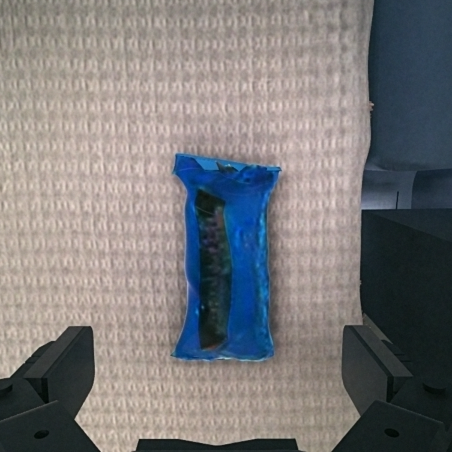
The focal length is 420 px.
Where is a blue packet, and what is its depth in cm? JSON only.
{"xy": [232, 331], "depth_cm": 22.9}
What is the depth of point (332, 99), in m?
0.237
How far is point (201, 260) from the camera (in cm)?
22.0
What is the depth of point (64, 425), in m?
0.075
